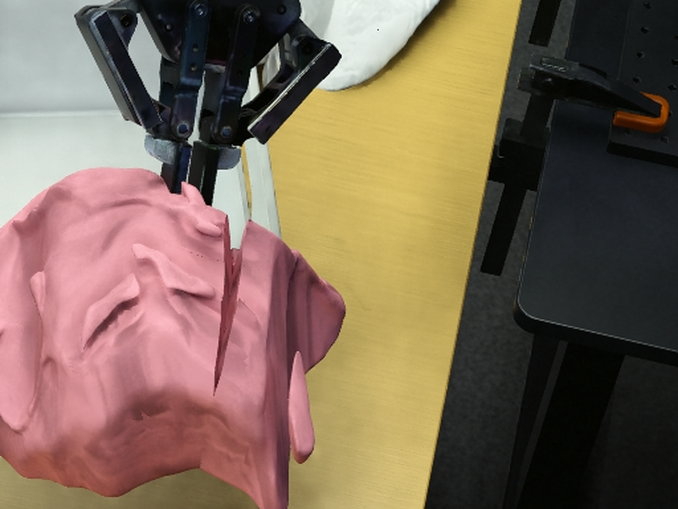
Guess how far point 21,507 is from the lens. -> 4.6 feet
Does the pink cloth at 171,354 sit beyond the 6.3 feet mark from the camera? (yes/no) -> no
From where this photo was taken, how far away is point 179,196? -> 3.7 feet
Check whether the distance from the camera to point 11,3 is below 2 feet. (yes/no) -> no
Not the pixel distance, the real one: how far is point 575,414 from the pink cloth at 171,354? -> 3.3 feet
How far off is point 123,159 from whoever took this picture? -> 5.1 feet
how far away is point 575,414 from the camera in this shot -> 6.8 feet
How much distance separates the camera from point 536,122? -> 5.4 feet
